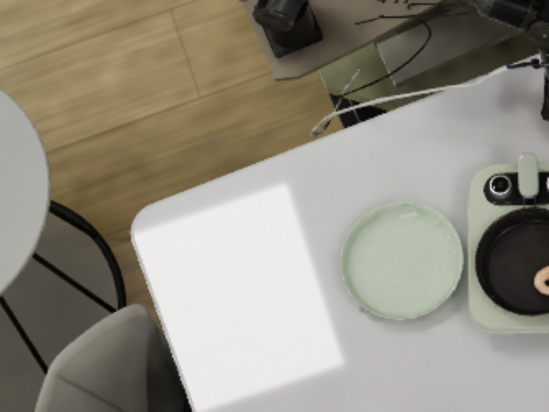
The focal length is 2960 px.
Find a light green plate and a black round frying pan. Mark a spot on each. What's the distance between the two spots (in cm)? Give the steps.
Light green plate: pixel (387, 248), depth ≈ 436.8 cm
Black round frying pan: pixel (536, 235), depth ≈ 429.8 cm
Offset across the image ≈ 21.7 cm
Depth offset = 436.8 - 429.8 = 7.0 cm
Distance = sqrt(offset across the image^2 + depth offset^2) = sqrt(21.7^2 + 7.0^2) = 22.8 cm
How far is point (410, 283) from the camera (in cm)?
434.2
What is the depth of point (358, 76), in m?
4.950
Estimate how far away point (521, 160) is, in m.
4.293
